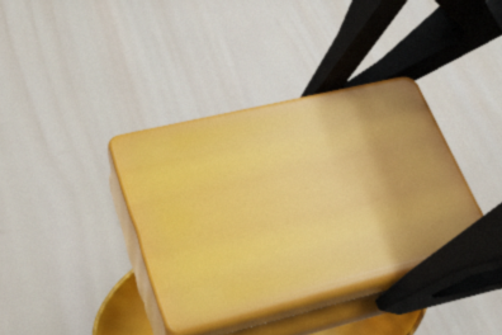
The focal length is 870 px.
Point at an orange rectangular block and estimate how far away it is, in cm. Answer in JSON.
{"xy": [369, 207], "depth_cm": 26.3}
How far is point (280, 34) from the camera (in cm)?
46.6
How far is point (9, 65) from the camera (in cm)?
43.3
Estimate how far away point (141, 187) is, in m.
0.257
